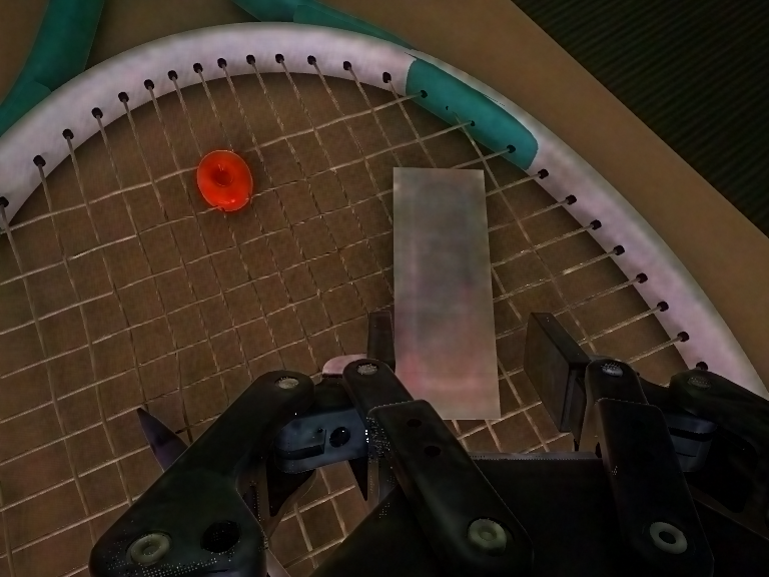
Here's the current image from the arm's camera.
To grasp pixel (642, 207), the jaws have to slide right.
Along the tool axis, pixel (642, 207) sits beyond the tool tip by 5.3 cm.
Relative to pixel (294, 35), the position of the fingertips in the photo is lower.
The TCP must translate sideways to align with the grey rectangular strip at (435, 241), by 0.5 cm left.
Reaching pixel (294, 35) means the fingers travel 5.8 cm left, 9.9 cm up and 7.4 cm forward.
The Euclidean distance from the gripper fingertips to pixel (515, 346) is 3.1 cm.
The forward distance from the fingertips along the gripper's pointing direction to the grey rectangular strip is 2.5 cm.
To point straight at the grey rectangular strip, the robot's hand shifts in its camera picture up.
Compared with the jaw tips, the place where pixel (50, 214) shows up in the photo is higher.
